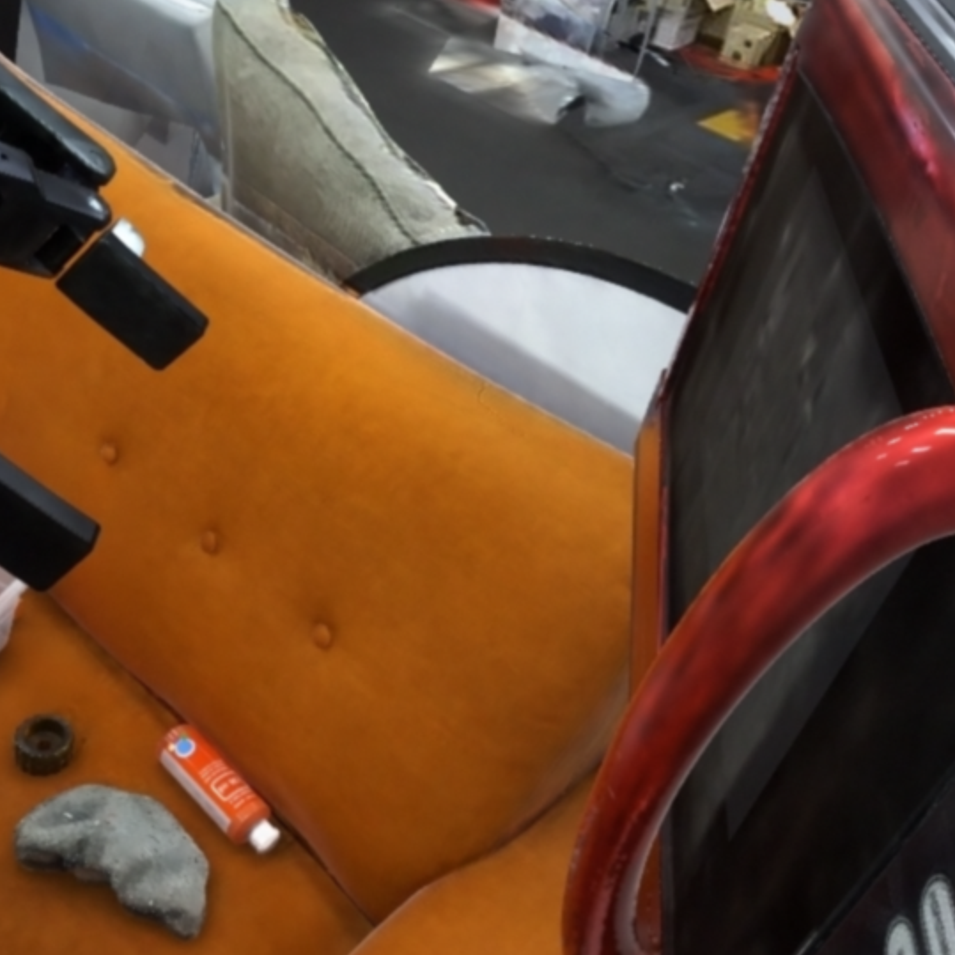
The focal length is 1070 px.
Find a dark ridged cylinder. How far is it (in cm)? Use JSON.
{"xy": [41, 732], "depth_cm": 113.6}
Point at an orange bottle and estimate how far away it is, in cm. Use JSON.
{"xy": [232, 798], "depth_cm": 108.3}
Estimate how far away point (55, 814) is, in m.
1.023
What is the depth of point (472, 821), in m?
0.966
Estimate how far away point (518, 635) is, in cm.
93.9
